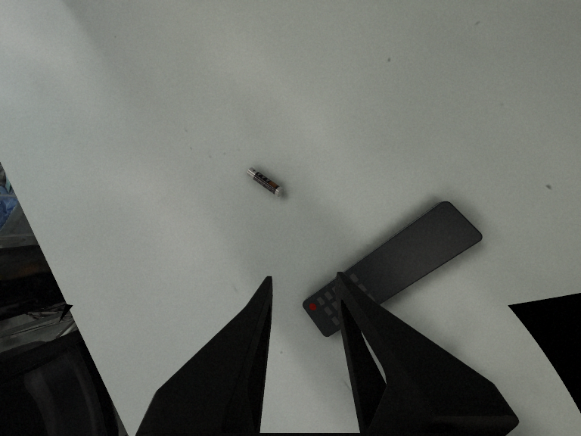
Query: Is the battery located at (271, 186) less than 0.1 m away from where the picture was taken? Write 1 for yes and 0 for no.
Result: 0
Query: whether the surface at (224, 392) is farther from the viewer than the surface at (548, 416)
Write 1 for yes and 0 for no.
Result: 0
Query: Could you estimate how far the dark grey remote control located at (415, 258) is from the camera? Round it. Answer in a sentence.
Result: From the lens, the dark grey remote control located at (415, 258) is about 0.17 m away.
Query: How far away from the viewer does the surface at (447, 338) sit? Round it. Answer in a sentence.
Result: The surface at (447, 338) has a depth from the camera of 0.18 m.
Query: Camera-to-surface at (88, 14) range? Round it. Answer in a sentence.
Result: The distance from the camera to the surface at (88, 14) comes out to 0.33 m.
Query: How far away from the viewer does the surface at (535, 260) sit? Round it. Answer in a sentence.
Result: The surface at (535, 260) has a depth from the camera of 0.16 m.
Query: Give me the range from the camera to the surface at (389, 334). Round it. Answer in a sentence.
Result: The distance between the lens and the surface at (389, 334) is 0.07 m.
